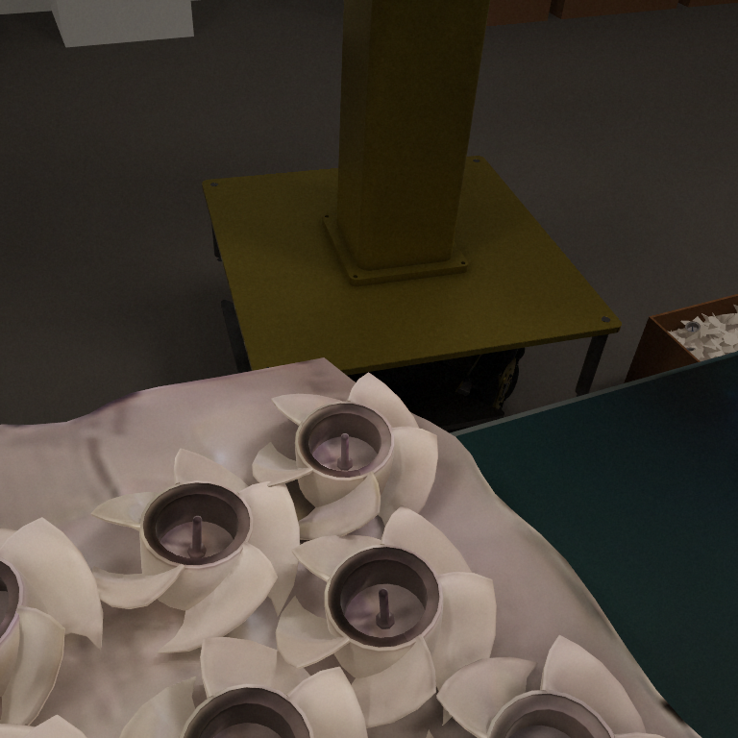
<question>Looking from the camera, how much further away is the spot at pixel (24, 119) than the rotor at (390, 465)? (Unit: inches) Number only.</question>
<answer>72.2</answer>
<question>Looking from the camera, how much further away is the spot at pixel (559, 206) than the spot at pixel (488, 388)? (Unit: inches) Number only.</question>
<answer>27.7</answer>
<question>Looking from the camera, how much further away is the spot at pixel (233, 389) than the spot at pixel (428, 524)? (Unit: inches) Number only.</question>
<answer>1.7</answer>
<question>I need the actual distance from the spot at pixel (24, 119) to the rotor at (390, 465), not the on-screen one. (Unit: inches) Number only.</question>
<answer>84.7</answer>
